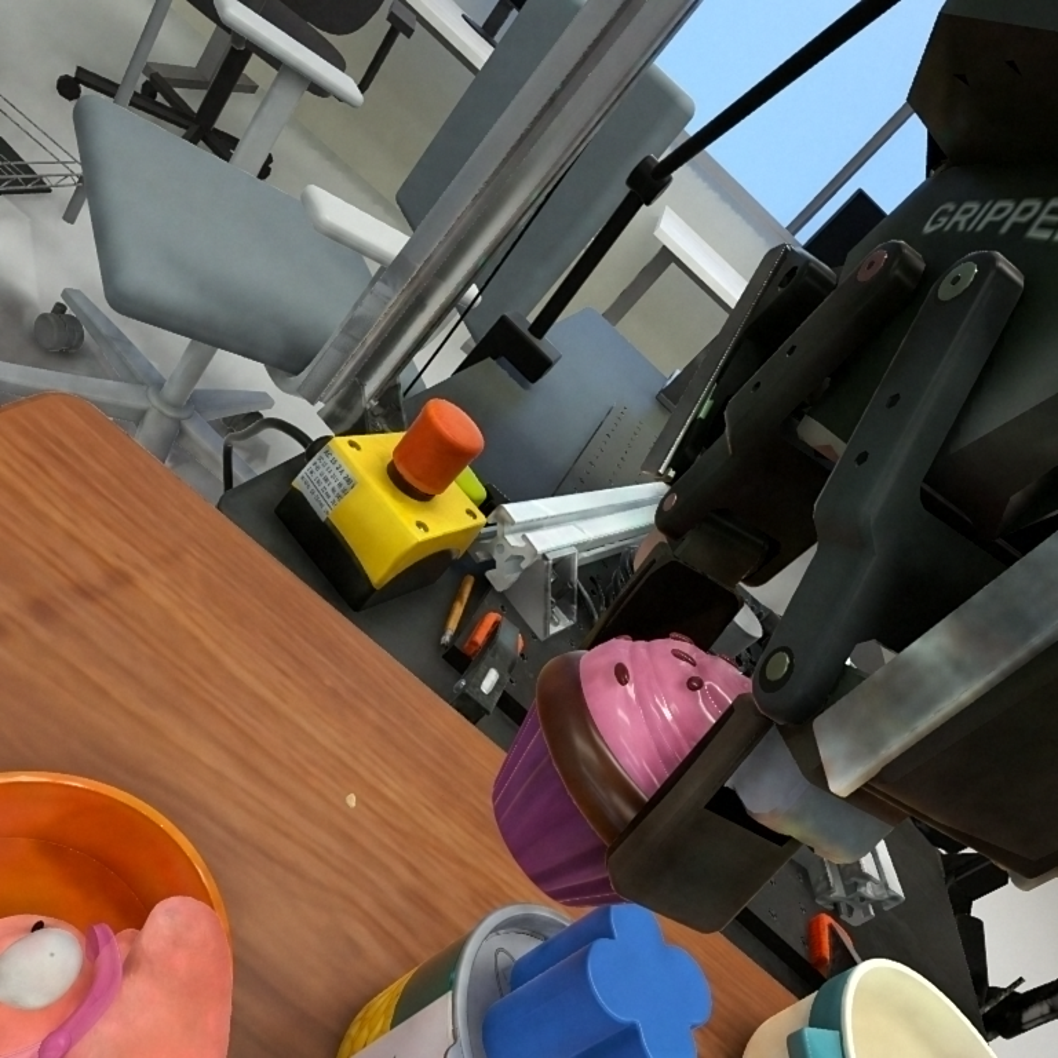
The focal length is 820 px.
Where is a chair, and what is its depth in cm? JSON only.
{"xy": [201, 223], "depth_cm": 109.3}
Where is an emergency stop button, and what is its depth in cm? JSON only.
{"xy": [368, 509], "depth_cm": 40.8}
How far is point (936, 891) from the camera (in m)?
0.664
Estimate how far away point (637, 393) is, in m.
1.120
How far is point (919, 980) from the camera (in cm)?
33.4
